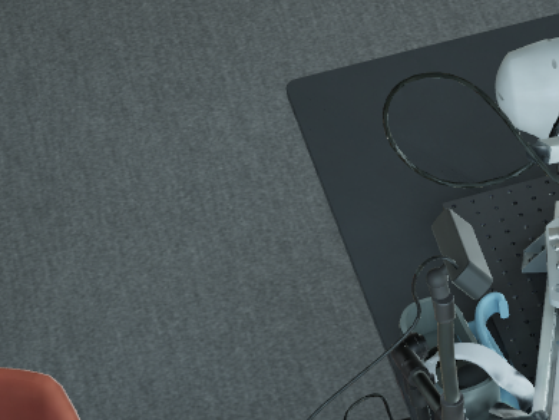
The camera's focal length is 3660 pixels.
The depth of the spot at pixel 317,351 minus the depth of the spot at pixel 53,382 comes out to 0.89 m.
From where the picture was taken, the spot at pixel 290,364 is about 5.77 m away.
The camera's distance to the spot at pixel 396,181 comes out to 4.87 m.
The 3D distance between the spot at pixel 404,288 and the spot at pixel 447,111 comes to 0.36 m.
